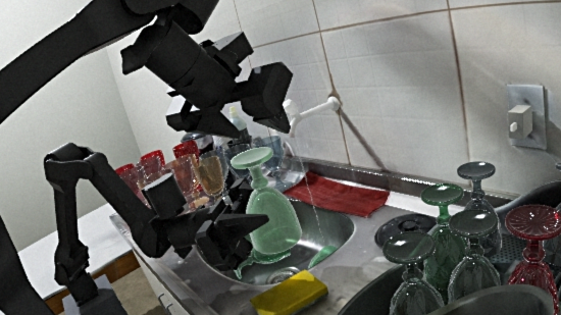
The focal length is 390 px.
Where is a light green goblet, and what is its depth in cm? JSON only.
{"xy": [282, 213], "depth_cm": 59.0}
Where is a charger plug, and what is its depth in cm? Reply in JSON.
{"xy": [517, 126], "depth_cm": 56.9}
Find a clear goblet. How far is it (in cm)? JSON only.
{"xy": [418, 246], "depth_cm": 45.4}
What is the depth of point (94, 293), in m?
0.799
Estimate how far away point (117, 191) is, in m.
0.627
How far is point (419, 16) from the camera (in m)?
0.675
